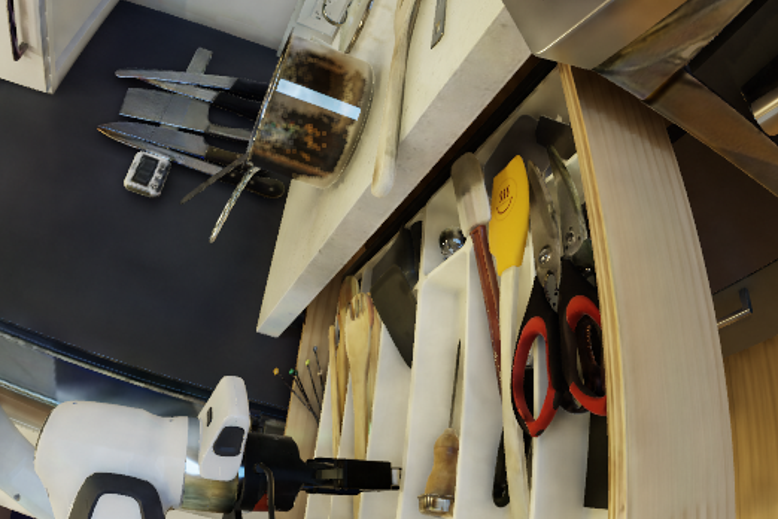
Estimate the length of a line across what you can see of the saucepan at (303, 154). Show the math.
Actual size ≈ 10.4 cm
Opposite edges: (252, 135), (344, 170)
Apparent size = √((344 − 252)² + (170 − 135)²) = 98 px
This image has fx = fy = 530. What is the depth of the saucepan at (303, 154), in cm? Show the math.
Depth = focal length × actual size / apparent size = 530 × 10.4 / 98 = 56.2 cm
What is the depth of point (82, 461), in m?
0.360
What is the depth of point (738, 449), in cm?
74.1
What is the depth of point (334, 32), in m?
1.075
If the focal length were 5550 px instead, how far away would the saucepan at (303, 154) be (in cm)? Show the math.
Depth = focal length × actual size / apparent size = 5550 × 10.4 / 98 = 589.0 cm
